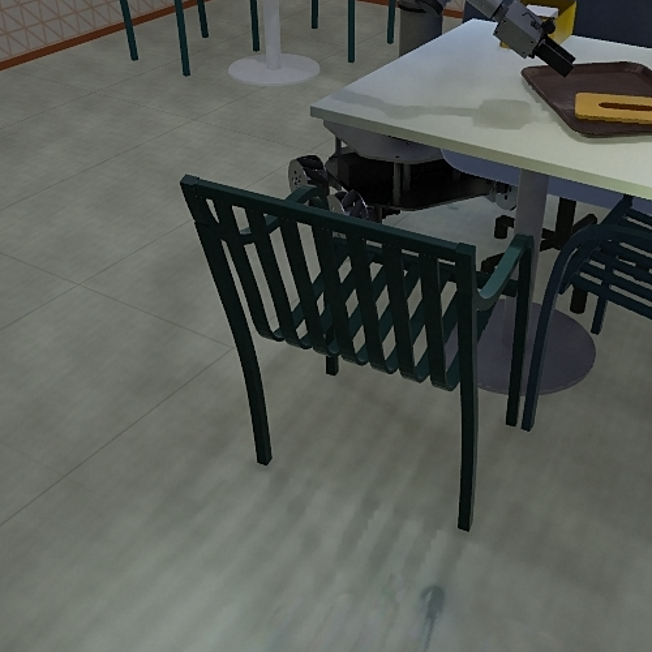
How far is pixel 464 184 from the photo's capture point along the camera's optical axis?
2.911m

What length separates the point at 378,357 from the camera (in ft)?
5.452

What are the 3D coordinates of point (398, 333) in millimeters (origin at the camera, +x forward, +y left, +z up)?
(1577, -128, -13)

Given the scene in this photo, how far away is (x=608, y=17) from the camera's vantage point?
99.01 inches

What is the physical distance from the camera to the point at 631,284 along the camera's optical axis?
195.9 cm

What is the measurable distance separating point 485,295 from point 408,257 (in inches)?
19.41

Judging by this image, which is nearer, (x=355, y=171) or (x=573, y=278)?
(x=573, y=278)

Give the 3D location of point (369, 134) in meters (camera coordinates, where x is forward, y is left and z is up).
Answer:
(2.857, -0.139, 0.607)

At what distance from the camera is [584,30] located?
101.06 inches

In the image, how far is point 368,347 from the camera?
165.1 centimetres

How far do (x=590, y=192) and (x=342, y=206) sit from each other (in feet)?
2.523

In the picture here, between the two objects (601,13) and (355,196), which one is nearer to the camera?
(601,13)

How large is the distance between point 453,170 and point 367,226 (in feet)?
5.536

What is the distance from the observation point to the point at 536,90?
194.6 centimetres

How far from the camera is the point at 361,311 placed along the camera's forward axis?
157.3cm

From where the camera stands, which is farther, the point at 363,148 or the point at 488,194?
the point at 488,194

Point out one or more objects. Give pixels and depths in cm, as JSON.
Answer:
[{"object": "green chair", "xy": [565, 262], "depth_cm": 187.0}]

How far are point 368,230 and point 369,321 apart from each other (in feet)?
0.787
